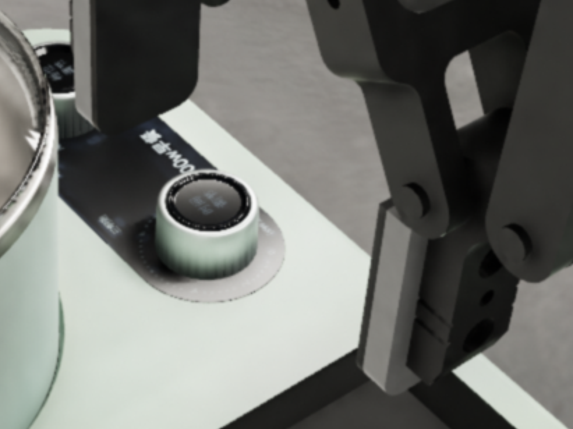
* **camera-to-point at (144, 198) distance:** 59 cm.
* **measured depth of the point at (201, 406):** 53 cm.
* **deeper object, the point at (434, 304) vs the point at (38, 364):** The point at (38, 364).
* **viewer distance to the point at (66, 20):** 75 cm.
* **the point at (349, 419) depth (from camera):** 54 cm.
* **the point at (289, 146) depth estimate:** 70 cm.
